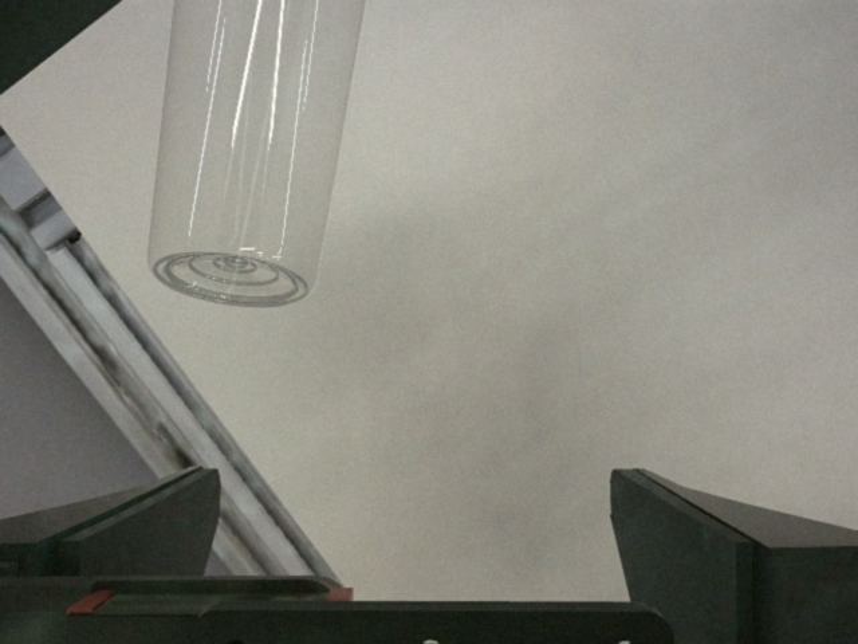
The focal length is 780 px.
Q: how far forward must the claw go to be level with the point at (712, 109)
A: 0.09 m
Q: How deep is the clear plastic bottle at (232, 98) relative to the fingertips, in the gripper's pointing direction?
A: 0.05 m
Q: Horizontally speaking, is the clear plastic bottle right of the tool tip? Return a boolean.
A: false
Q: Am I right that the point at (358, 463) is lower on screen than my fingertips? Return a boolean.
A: false
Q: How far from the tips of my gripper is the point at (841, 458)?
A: 0.21 m
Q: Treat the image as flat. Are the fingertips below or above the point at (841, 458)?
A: below
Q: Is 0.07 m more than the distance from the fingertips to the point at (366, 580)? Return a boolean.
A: false
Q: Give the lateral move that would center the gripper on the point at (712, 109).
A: 0.10 m right
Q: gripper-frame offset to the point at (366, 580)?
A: 0.02 m left / 0.06 m down / 0.17 m forward
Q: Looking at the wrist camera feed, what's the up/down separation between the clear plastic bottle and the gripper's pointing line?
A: 0.12 m up
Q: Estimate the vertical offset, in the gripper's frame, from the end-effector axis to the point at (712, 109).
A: 0.13 m up
